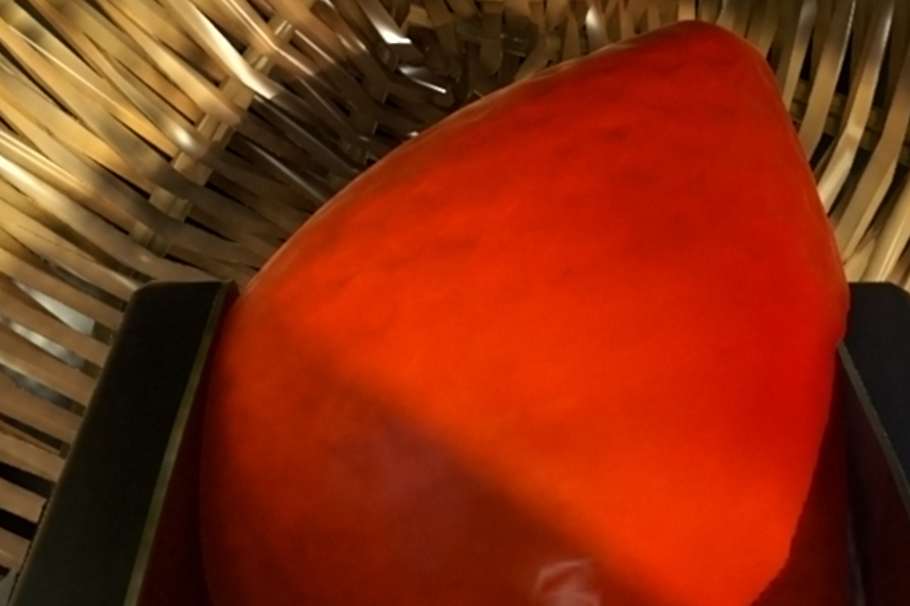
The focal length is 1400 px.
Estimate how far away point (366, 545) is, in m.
0.074
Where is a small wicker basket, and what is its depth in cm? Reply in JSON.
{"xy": [336, 32], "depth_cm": 14.1}
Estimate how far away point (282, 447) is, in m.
0.077
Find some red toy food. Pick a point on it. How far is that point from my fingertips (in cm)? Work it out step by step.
Where the fingertips would meet: at (515, 383), depth ~ 10.0 cm
Red toy food: at (624, 361), depth ~ 7.6 cm
Ahead = object depth - fingertip depth = 7.6 - 10.0 = -2.4 cm
Right of the fingertips ~ 0.5 cm
Down from the fingertips ~ -0.4 cm
Total distance = sqrt(ahead**2 + right**2 + down**2) = sqrt((-2.4)**2 + 0.5**2 + (-0.4)**2) = 2.5 cm
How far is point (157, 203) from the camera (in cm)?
14.5
